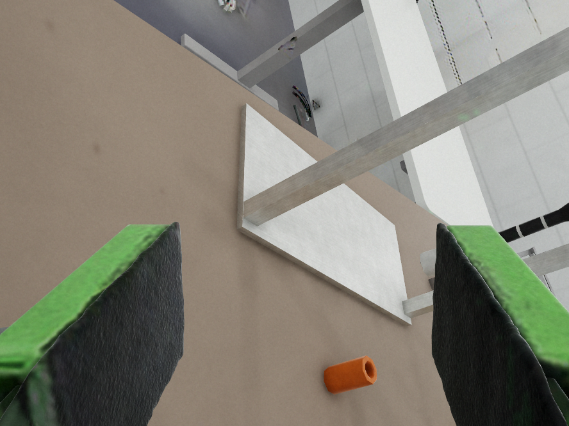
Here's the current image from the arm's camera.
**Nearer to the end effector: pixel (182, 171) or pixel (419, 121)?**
Pixel (419, 121).

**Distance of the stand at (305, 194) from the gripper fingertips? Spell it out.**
Three hundred eighty-two millimetres.

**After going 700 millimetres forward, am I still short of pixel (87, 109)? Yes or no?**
No.

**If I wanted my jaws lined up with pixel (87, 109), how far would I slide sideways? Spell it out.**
Left: one hundred eighty-four millimetres.

